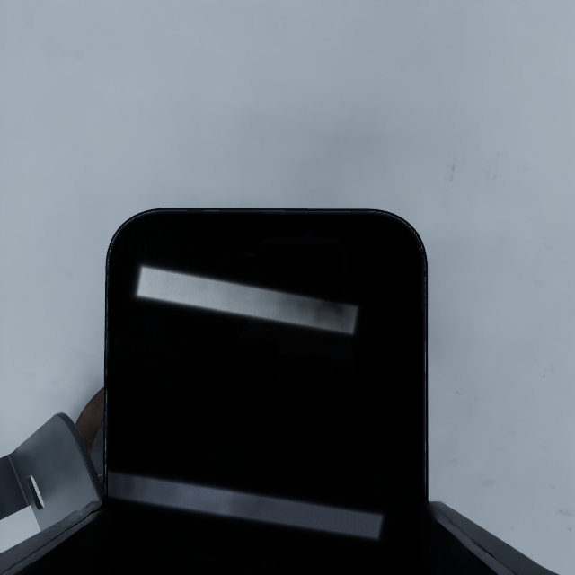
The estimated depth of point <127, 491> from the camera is 0.113 metres.
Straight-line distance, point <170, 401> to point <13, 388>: 0.192 metres.
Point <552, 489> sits 0.245 metres from the camera.
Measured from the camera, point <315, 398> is 0.113 metres away.
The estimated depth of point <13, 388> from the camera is 0.264 metres.
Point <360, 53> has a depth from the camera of 0.276 metres.
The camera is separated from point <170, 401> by 0.113 metres.
